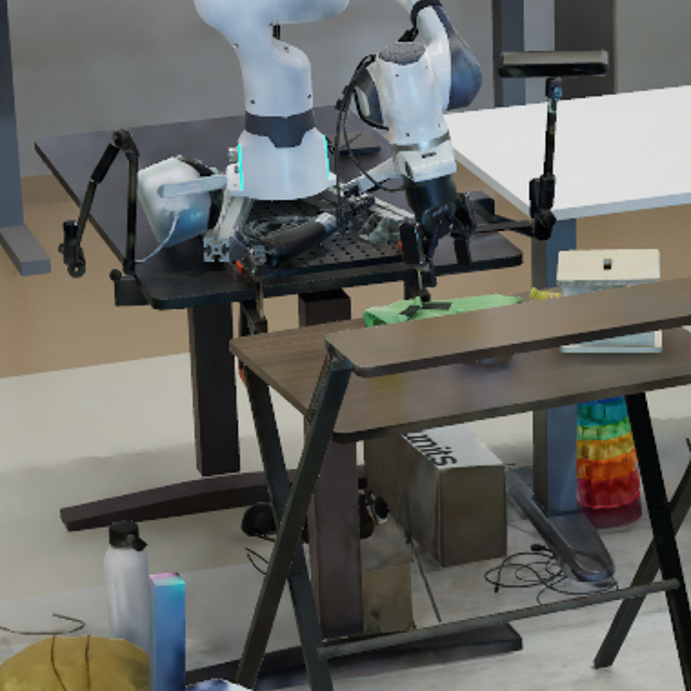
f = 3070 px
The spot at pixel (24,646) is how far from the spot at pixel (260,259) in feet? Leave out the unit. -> 2.9
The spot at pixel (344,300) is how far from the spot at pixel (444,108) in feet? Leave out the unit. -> 1.7
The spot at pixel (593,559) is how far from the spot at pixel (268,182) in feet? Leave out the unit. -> 3.1
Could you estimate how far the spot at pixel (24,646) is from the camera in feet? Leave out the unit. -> 17.3
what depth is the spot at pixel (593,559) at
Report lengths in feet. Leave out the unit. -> 17.8
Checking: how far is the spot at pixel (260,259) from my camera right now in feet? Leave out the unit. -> 15.8
